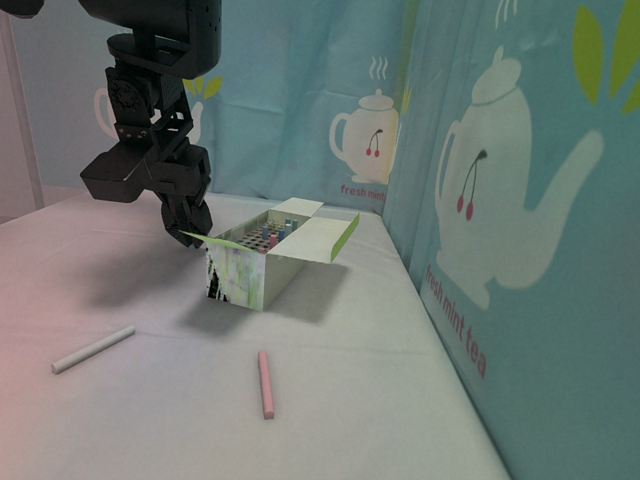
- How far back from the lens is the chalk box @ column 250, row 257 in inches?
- approximately 14.9 in
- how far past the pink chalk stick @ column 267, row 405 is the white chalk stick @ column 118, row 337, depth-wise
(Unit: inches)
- approximately 2.3 in
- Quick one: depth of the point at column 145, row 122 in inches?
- approximately 13.9 in
